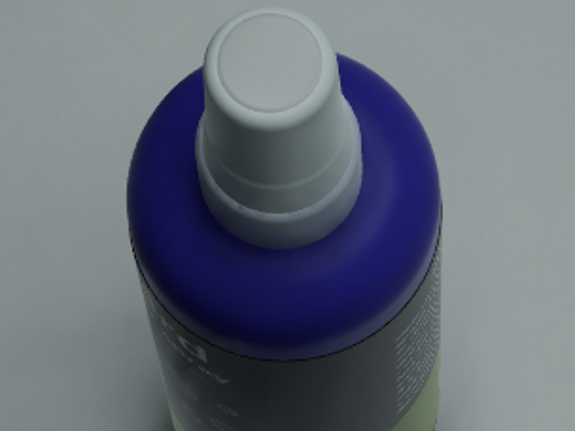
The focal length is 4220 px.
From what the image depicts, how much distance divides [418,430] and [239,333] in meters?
0.10

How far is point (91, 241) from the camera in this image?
79.5cm

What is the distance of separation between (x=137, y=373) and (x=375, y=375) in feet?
0.36

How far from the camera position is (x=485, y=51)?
80.4cm

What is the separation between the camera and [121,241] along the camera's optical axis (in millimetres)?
795

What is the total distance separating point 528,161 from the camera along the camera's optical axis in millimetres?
797

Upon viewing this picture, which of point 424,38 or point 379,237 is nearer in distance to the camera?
point 379,237

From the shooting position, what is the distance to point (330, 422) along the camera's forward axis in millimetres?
701

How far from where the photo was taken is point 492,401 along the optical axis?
0.78 metres

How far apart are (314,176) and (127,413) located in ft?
0.56

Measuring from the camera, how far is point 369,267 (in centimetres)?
64.8

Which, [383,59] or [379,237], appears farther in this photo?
[383,59]

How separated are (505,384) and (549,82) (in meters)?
0.06

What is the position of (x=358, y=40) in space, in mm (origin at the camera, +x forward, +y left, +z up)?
(805, -14, 33)

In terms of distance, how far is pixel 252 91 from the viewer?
600 mm

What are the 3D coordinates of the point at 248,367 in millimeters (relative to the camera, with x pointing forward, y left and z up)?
(668, 6, -24)
